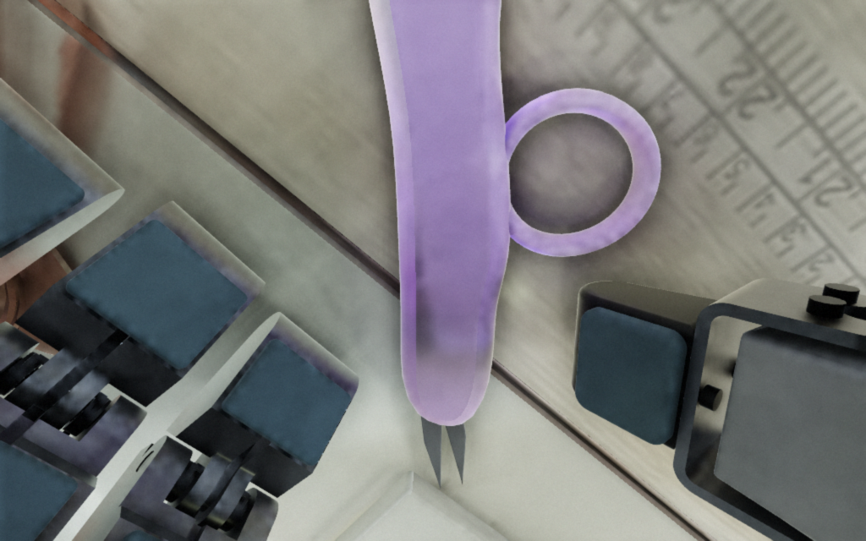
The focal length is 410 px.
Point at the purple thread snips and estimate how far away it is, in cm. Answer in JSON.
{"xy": [450, 73], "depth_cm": 6.9}
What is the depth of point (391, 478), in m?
0.12
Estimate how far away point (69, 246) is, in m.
0.10
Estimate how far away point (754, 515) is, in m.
0.06
